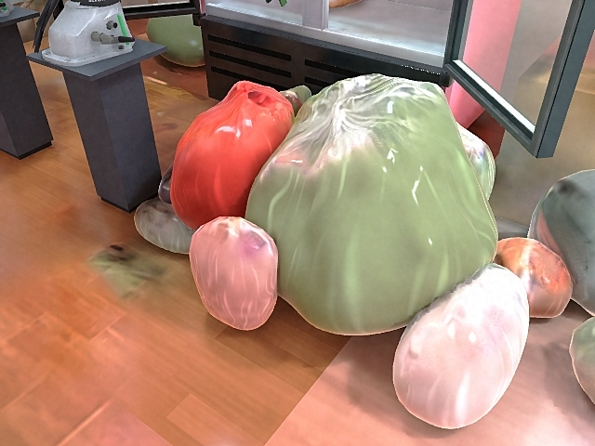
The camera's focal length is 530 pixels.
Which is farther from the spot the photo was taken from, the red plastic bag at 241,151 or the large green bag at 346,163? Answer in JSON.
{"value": "red plastic bag"}

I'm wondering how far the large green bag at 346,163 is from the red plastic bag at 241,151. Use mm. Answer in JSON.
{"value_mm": 264}

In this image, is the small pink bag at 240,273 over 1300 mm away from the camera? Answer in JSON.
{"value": false}

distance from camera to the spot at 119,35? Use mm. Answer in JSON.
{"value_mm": 1283}

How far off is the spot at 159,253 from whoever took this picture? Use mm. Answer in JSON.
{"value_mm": 1362}

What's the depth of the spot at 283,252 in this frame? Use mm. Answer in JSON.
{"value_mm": 1037}

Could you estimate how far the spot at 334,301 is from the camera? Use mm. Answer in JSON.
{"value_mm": 954}

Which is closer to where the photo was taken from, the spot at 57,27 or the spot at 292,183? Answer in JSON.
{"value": "spot at 292,183"}

